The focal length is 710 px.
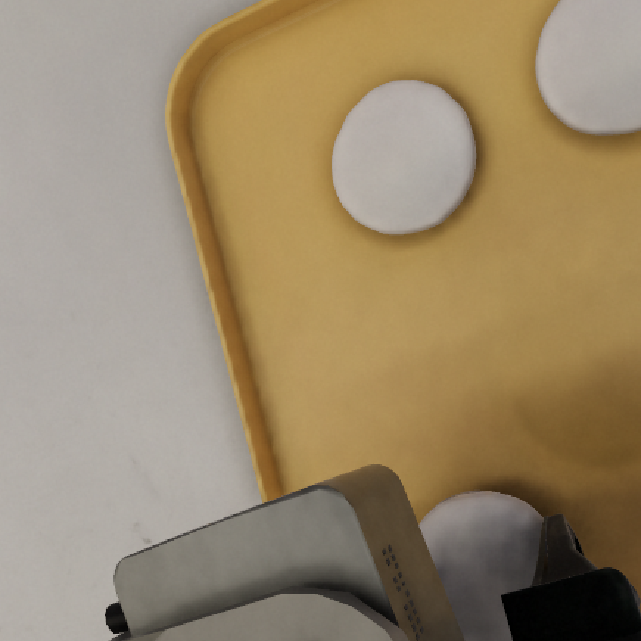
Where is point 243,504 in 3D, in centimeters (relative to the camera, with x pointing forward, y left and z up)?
(30.0, 3.3, -7.9)

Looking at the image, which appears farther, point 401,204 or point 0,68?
point 0,68

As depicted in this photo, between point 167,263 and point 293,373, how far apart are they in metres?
0.076

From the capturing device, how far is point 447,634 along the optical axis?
0.097 metres

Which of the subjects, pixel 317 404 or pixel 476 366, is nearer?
pixel 476 366

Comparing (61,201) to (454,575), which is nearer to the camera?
(454,575)

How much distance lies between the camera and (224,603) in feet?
0.307

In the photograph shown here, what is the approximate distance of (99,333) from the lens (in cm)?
32.3

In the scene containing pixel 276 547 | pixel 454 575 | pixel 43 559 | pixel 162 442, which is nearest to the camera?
pixel 276 547

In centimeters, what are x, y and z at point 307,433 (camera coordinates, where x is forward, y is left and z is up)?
(28.6, 0.5, -4.6)

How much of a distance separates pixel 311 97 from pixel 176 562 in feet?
0.725

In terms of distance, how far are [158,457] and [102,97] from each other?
0.525 feet

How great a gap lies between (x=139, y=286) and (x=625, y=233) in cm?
19.6

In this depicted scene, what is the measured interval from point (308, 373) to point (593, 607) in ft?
0.572

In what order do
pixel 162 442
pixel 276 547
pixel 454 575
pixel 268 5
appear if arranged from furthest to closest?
pixel 162 442 > pixel 268 5 > pixel 454 575 > pixel 276 547

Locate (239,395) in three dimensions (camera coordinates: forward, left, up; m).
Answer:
(0.283, 0.032, -0.030)

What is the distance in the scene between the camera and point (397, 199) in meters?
0.263

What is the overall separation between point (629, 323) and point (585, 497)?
63mm

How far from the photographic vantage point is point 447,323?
0.872ft

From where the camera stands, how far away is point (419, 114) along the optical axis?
260 millimetres

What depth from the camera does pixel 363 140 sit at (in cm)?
26.7

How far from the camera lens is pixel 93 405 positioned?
325 millimetres

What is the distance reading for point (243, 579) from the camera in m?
0.093
